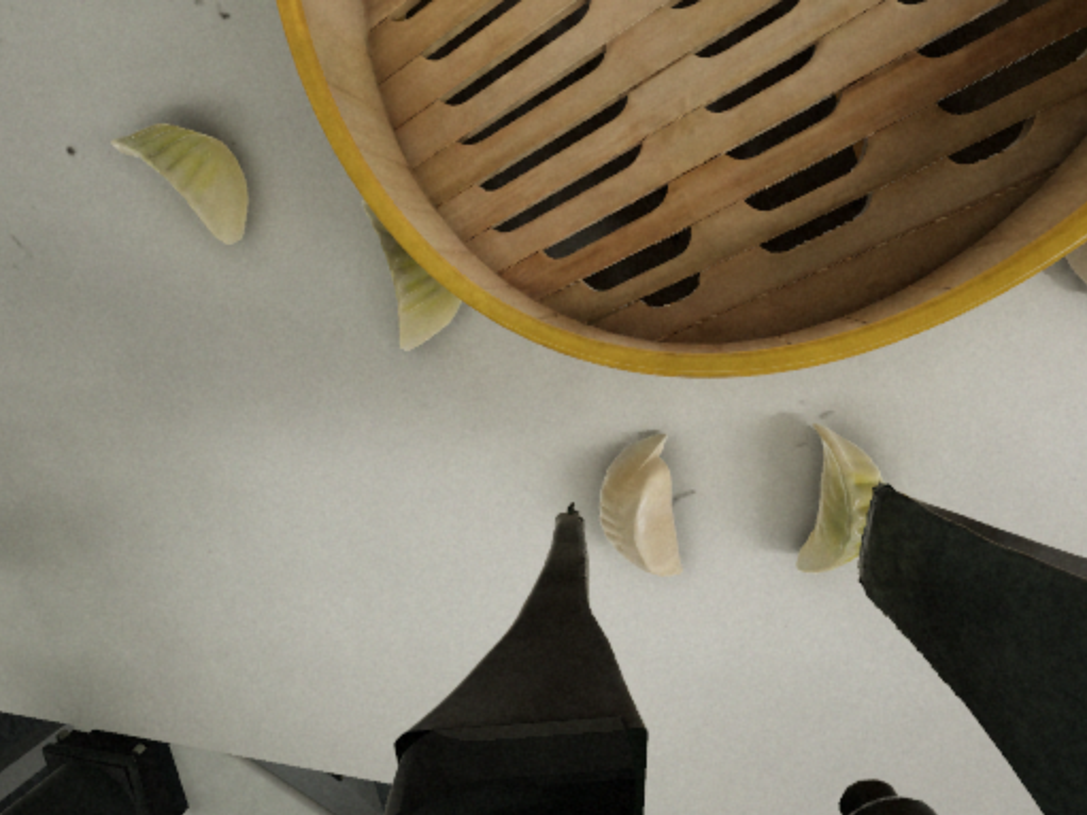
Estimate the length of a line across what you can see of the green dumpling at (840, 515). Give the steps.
Real span: about 4.3 cm
Edges: (834, 567), (850, 440)
Span in pixels = sqrt((850 - 834)^2 + (567 - 440)^2) = 128 px
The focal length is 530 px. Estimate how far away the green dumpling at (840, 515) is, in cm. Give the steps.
Depth = focal length * real span / span in pixels = 530 * 4.3 / 128 = 17.8 cm
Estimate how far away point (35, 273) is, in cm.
26.2
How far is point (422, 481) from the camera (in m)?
0.239
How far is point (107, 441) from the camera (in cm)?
28.2
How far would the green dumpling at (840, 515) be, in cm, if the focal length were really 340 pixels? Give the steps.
Depth = focal length * real span / span in pixels = 340 * 4.3 / 128 = 11.4 cm
